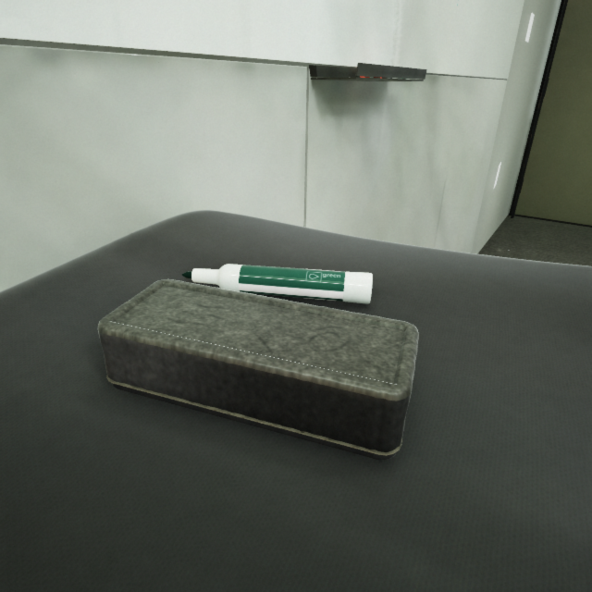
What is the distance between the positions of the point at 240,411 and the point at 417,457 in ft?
0.22

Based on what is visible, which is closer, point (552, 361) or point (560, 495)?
point (560, 495)

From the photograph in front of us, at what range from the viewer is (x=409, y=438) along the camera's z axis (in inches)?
6.41

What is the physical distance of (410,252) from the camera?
34.8cm

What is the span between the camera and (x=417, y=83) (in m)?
1.02

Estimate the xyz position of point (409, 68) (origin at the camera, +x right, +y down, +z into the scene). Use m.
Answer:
(0.201, -0.403, 0.753)

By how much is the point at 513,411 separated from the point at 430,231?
1384 millimetres

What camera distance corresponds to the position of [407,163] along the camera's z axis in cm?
110.7

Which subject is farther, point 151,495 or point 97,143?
point 97,143

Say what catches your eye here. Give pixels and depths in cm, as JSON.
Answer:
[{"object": "marker", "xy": [280, 281], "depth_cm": 25.3}, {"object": "dark grey eraser", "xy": [155, 337], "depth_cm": 16.3}]

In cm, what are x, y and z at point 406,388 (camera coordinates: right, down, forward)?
(3.7, 3.0, 14.0)

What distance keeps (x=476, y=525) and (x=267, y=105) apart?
1.870 feet

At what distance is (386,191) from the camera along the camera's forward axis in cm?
103.4

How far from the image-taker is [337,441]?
153 millimetres

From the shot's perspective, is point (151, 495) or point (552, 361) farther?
point (552, 361)

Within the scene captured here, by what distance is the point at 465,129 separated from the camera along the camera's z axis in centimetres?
152.0

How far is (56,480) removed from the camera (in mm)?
144

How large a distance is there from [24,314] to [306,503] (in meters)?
0.18
